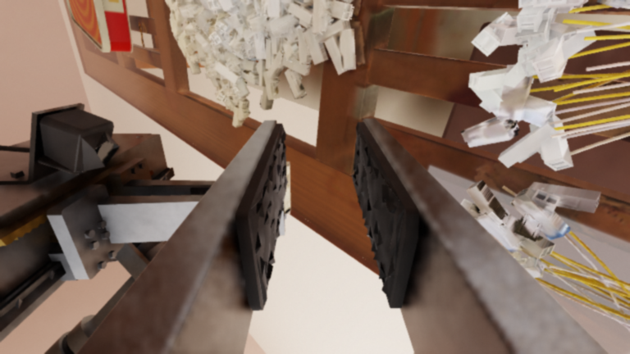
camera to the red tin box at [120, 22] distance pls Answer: 518 millimeters.
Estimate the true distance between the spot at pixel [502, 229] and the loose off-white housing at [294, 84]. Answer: 205 millimeters.
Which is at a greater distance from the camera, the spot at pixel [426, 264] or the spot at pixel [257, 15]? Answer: The spot at pixel [257, 15].
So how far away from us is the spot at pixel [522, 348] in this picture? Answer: 22 millimeters.
